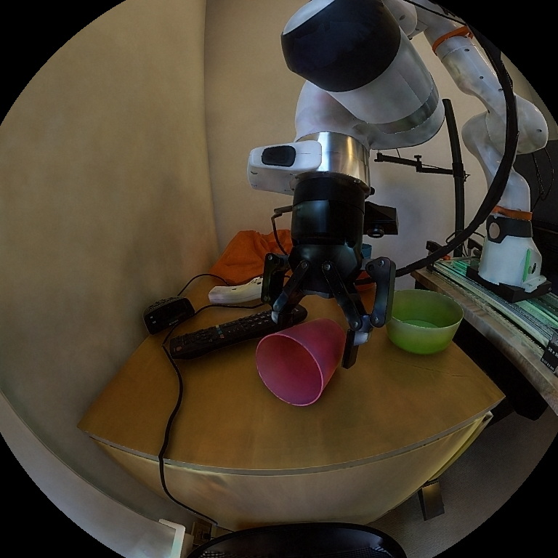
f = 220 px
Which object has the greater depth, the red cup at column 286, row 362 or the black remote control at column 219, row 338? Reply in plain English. Between the black remote control at column 219, row 338 and the red cup at column 286, row 362, the one that lies farther from the camera is the black remote control.
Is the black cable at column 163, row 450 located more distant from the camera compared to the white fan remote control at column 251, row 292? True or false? False.
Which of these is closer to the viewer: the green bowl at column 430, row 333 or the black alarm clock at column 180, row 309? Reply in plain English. In this photo, of the green bowl at column 430, row 333 and the black alarm clock at column 180, row 309, the one closer to the camera is the green bowl.
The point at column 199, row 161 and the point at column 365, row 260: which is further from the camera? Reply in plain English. In terms of distance to the camera, between the point at column 199, row 161 and the point at column 365, row 260 the larger belongs to the point at column 199, row 161.
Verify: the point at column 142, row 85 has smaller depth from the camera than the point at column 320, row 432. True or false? False.
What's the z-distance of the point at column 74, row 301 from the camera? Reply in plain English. The camera sees the point at column 74, row 301 at a depth of 7.8 in.
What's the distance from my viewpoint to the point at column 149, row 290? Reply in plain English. The point at column 149, row 290 is at a depth of 15.4 in.
